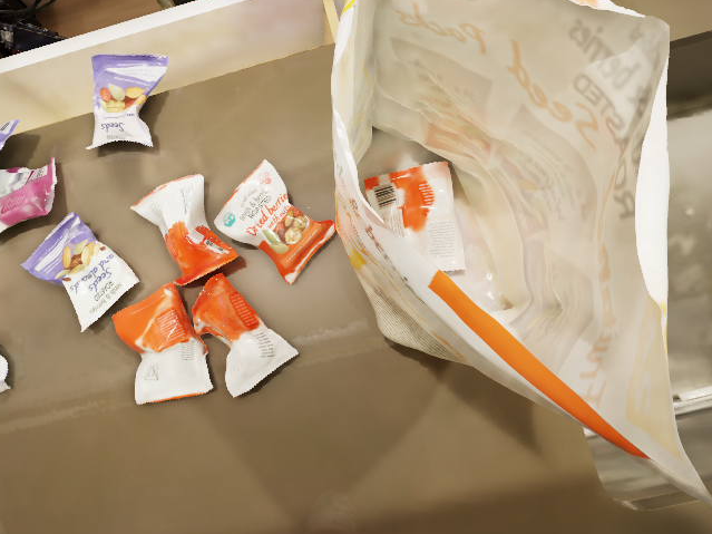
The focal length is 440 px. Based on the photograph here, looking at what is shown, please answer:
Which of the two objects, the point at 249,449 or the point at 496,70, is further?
the point at 249,449

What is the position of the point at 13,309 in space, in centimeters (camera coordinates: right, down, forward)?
(-35.6, 4.4, 40.3)

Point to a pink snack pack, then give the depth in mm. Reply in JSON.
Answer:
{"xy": [23, 194], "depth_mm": 386}

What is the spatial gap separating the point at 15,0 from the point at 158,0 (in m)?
1.137

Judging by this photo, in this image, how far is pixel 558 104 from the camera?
0.222 metres

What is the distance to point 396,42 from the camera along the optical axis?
27.9 cm

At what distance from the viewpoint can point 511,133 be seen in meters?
0.270

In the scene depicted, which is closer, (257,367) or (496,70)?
(496,70)

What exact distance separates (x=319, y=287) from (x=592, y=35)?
11.47 inches

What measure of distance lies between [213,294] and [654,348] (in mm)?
332

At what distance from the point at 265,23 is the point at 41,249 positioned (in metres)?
0.387

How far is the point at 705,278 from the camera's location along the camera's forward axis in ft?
2.204

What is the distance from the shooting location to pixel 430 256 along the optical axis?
1.350ft

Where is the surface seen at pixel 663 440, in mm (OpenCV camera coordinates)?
(99, 57, 162)

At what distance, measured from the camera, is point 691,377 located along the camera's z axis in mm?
655

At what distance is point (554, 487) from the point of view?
0.414m

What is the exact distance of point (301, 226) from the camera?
0.398m

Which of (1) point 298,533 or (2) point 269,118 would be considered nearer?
(1) point 298,533
